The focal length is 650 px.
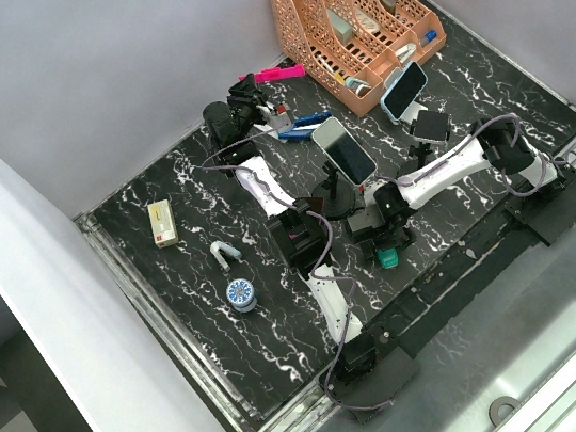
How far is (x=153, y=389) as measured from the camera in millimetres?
1002

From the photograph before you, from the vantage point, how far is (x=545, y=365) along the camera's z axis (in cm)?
144.1

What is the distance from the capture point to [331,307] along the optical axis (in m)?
1.29

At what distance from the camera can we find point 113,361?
0.88m

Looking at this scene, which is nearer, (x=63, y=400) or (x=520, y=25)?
(x=520, y=25)

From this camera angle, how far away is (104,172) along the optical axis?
5.511 ft

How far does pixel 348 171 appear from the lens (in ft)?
4.47

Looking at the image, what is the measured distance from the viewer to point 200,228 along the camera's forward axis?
1.67m

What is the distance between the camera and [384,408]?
1445mm

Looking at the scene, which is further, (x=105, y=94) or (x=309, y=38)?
(x=309, y=38)

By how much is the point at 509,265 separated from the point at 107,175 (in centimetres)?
103.1

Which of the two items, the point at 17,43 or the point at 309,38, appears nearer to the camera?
the point at 17,43

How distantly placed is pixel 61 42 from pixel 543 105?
3.876ft

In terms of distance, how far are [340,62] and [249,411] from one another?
37.58 inches

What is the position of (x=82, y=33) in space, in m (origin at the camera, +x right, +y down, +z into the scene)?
(-0.411, -0.365, 1.316)

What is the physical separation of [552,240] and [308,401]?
2.239 feet

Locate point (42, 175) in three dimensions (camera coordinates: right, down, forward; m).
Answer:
(-0.574, -0.094, 1.529)
